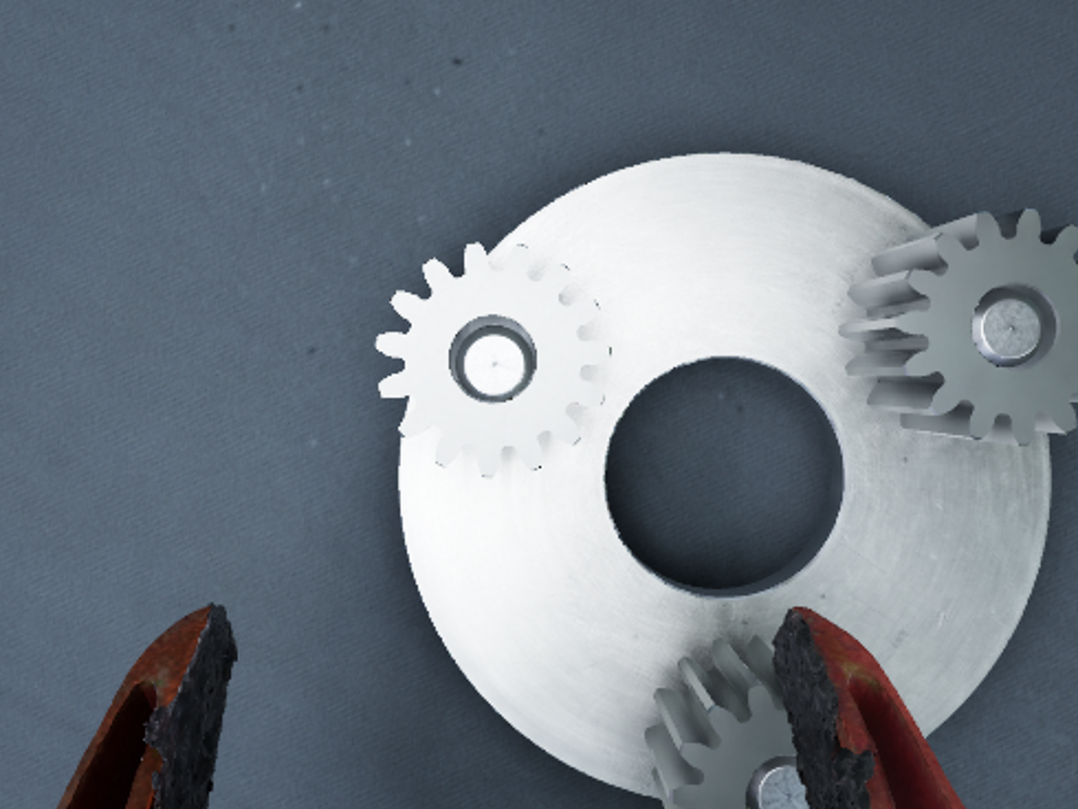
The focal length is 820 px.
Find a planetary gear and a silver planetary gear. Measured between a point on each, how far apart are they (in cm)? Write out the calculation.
Planetary gear: pixel (931, 293), depth ≈ 14.6 cm
Silver planetary gear: pixel (518, 418), depth ≈ 14.6 cm
Difference in the image plane ≈ 7.7 cm
Depth difference = 14.6 − 14.6 = 0.0 cm
Distance = √(difference in the image plane² + depth difference²) = √(7.7² + 0.0²) = 7.7 cm
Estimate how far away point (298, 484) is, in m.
0.180
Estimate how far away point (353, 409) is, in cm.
18.1
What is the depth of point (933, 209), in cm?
18.1
